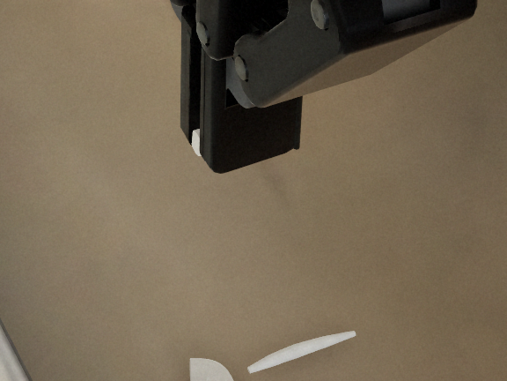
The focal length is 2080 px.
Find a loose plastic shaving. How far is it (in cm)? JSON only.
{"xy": [275, 357], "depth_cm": 50.6}
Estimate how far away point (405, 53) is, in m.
0.389
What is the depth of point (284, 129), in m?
0.451
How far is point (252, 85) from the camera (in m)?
0.401
